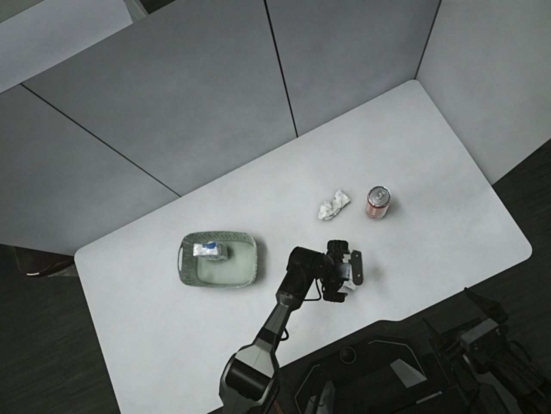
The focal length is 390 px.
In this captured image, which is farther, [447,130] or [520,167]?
[520,167]

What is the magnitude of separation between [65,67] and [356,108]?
2.702 ft

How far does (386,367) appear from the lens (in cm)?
155.2

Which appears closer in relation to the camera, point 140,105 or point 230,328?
point 140,105

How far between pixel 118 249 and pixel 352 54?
0.877m

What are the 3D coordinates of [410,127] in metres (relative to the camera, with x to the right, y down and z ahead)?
(0.396, -0.233, 1.158)

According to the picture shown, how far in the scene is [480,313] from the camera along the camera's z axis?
1685mm

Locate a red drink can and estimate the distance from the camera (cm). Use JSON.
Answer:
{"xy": [380, 199], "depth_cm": 97.7}

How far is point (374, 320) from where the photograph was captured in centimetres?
105.1

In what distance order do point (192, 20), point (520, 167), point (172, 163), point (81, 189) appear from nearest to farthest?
point (192, 20), point (81, 189), point (172, 163), point (520, 167)

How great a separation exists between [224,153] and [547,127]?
747 millimetres

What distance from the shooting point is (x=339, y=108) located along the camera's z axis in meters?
1.159

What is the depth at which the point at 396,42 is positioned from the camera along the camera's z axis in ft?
3.183

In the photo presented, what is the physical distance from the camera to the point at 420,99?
46.16 inches

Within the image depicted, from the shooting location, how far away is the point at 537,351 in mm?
1617

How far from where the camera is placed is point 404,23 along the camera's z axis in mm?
911

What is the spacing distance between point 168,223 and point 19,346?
1411 millimetres

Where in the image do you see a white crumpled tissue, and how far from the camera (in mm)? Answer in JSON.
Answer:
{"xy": [333, 210], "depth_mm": 1117}

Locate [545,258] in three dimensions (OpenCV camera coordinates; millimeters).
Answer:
(1157, 219, 1692)

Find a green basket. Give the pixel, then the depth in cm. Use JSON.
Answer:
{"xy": [239, 274], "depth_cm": 113.7}
